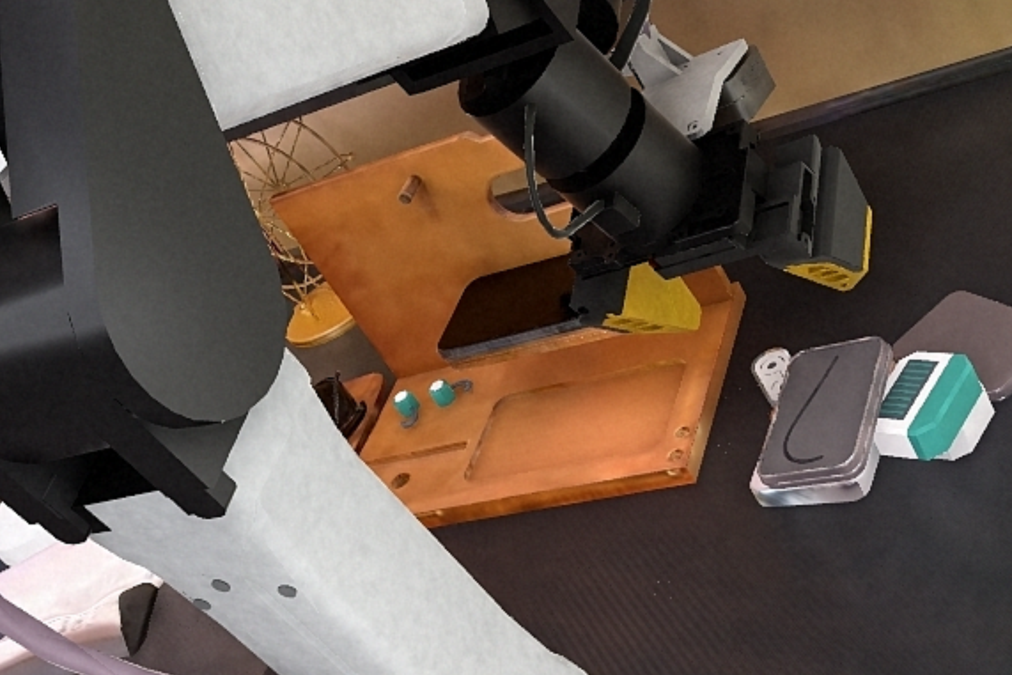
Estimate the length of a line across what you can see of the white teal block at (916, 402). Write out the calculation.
Actual span ≈ 4.3 cm
Edges: (884, 395), (969, 415)
Span in the image = √((969 − 884)² + (415 − 395)²) = 87 px
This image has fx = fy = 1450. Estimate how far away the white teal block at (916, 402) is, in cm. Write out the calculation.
Depth = focal length × actual span ÷ span in the image = 1450 × 4.3 ÷ 87 = 71.7 cm
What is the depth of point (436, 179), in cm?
93.5
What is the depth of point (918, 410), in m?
0.730
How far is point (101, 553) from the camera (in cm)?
105.8
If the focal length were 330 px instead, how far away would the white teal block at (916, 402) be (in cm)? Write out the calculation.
Depth = focal length × actual span ÷ span in the image = 330 × 4.3 ÷ 87 = 16.3 cm
